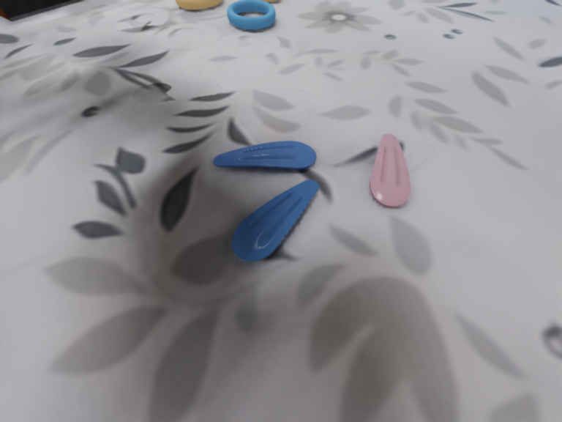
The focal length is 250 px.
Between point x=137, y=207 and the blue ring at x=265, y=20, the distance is 0.17 m.
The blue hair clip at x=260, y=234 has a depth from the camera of 0.09 m.
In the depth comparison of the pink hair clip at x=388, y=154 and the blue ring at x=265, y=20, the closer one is the pink hair clip.
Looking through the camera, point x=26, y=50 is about 0.17 m away.
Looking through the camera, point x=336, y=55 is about 0.17 m away.
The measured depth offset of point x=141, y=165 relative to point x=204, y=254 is 0.02 m.
